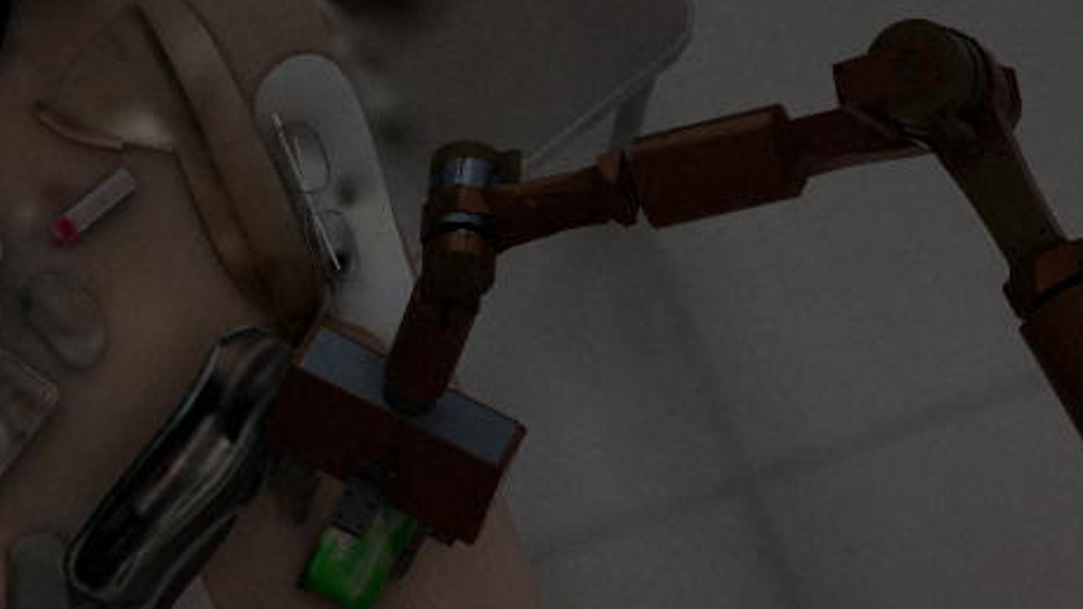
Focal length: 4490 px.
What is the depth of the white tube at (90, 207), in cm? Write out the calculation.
Real size ≈ 6.7 cm
Endpoints: (54, 238), (129, 176)
Apparent size = √((129 - 54)² + (238 - 176)²) = 97 px
Distance from the camera = focal length · real size / apparent size = 4490 · 6.7 / 97 = 310.1 cm
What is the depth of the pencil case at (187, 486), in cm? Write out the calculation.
Real size ≈ 21.5 cm
Endpoints: (100, 608), (289, 345)
Apparent size = √((289 - 100)² + (608 - 345)²) = 324 px
Distance from the camera = focal length · real size / apparent size = 4490 · 21.5 / 324 = 297.9 cm
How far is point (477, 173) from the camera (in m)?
2.825
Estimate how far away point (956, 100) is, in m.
2.603
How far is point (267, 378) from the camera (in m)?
2.974
